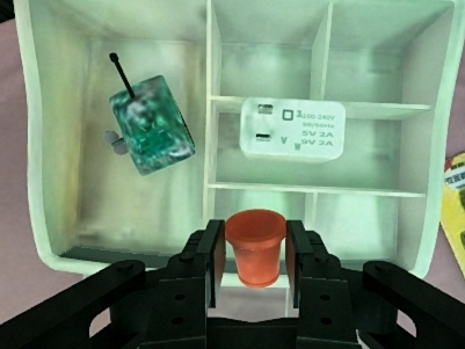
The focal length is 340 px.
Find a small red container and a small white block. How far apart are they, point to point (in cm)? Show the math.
Small red container: pixel (253, 255), depth ≈ 15.2 cm
Small white block: pixel (270, 125), depth ≈ 15.8 cm
Gap across the image ≈ 6.0 cm
Depth gap = 15.8 - 15.2 = 0.6 cm
Total distance = sqrt(gap across the image^2 + depth gap^2) = sqrt(6.0^2 + 0.6^2) = 6.0 cm
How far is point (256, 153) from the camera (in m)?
0.159
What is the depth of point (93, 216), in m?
0.207
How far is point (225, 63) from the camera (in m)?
0.208
